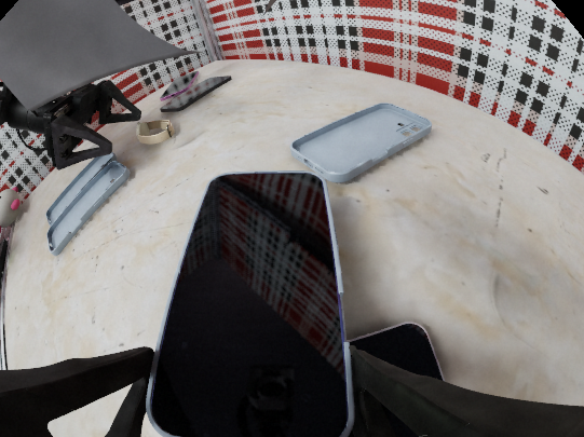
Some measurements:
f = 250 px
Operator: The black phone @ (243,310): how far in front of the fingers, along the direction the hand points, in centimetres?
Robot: approx. 1.5 cm
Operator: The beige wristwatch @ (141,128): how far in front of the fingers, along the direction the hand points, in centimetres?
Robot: approx. 25.8 cm
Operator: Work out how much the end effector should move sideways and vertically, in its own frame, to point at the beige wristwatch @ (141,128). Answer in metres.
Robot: left 0.199 m, up 0.187 m
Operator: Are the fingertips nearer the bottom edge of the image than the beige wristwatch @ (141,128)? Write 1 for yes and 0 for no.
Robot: 1
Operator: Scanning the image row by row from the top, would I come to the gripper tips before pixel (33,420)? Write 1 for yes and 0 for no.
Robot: 1
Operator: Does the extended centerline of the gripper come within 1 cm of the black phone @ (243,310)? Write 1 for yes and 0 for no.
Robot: 0
